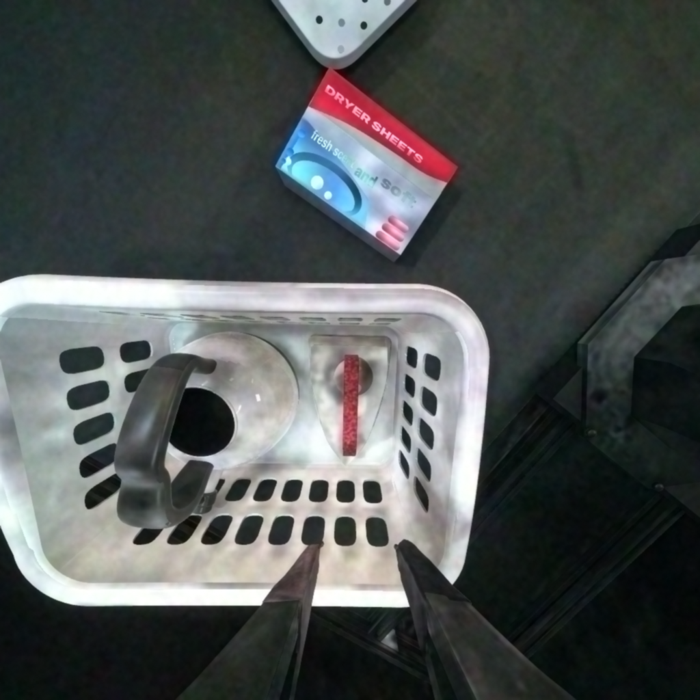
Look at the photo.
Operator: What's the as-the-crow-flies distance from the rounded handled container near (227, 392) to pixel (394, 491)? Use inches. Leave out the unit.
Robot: 7
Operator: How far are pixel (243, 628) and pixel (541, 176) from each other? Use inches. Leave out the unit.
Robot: 13
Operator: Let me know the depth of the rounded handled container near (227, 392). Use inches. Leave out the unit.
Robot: 7
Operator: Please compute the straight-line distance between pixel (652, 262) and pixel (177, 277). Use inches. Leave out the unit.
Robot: 16
